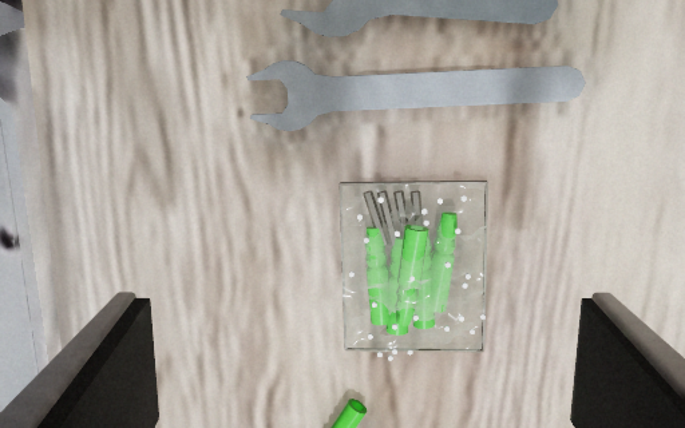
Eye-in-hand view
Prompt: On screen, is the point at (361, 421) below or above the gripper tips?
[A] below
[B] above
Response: A

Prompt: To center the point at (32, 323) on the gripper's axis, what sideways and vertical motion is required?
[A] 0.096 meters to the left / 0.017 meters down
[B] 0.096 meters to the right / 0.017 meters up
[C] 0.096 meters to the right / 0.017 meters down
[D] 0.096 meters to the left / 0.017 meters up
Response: A

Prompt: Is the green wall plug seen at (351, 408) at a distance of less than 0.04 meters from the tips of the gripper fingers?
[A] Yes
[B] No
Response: B

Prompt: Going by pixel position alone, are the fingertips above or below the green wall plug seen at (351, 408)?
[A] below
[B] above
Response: B

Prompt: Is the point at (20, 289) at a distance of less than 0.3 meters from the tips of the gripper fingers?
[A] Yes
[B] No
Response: A

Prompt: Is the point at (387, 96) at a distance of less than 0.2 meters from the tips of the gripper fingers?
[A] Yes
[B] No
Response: A

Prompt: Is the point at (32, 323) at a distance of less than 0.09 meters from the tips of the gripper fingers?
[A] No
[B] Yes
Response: A

